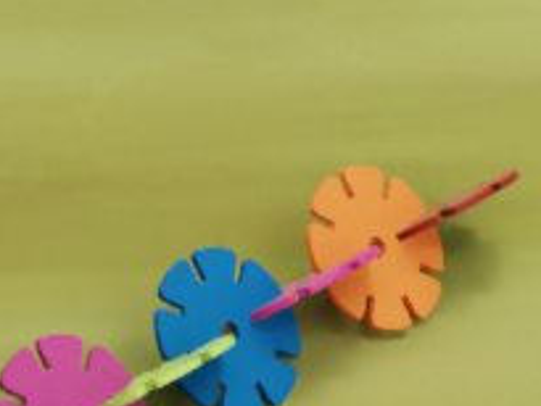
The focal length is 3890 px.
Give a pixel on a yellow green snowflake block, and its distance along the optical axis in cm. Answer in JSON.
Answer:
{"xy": [175, 370], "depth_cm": 69.3}

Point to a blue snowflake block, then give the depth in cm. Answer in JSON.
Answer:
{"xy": [241, 362], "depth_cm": 72.2}

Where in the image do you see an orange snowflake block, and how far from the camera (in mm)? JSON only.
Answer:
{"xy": [370, 283], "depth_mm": 747}

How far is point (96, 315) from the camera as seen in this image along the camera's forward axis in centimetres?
74.6

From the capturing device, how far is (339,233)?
746mm

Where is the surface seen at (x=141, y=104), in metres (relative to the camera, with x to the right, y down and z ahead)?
(-0.027, -0.021, 0.811)

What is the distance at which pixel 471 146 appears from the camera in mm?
811

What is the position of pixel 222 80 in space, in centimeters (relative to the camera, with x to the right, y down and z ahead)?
(-1.0, -2.6, 82.3)

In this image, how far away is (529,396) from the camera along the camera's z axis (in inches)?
29.05

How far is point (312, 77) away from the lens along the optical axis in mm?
827

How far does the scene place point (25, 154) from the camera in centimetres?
79.1

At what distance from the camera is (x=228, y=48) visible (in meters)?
0.834

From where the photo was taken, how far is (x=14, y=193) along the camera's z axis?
778mm
